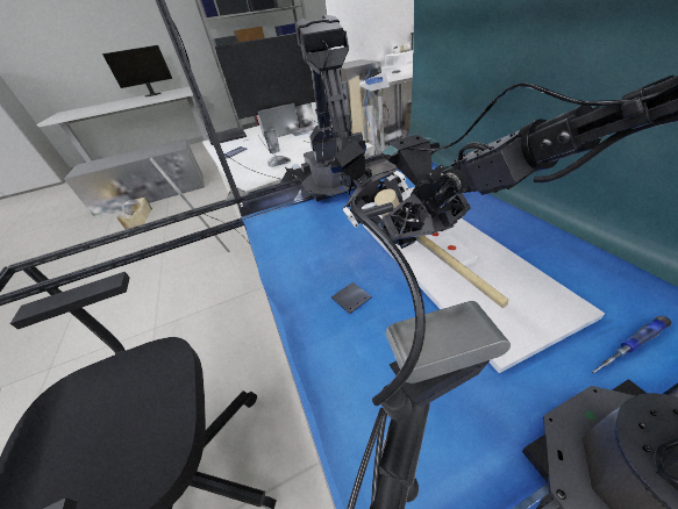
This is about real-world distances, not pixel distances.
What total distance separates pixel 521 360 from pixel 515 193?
51.4 cm

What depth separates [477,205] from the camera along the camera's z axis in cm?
81.3

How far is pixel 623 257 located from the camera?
0.578 m

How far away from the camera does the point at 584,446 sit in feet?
1.083

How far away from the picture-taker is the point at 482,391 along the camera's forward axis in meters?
0.427

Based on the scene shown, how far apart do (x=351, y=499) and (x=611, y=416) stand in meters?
0.310

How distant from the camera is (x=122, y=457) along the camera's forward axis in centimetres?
67.5

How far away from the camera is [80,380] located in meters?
0.856

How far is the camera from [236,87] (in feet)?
4.766

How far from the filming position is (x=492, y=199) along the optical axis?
82.6 centimetres

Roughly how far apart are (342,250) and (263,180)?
2.079 feet

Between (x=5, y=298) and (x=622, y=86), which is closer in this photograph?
(x=622, y=86)

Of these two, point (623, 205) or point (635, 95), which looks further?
point (623, 205)

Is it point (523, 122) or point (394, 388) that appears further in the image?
point (523, 122)

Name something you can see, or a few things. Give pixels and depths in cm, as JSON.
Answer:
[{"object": "thin plate", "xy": [344, 298], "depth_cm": 60.9}, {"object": "screwdriver", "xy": [643, 332], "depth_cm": 44.0}, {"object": "wooden hammer", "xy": [500, 298], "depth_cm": 41.0}]

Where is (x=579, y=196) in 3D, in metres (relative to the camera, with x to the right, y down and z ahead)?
(0.552, -0.131, 0.652)

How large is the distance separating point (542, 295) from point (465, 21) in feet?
2.422

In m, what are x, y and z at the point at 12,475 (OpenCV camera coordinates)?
(-0.745, 0.507, 0.680)
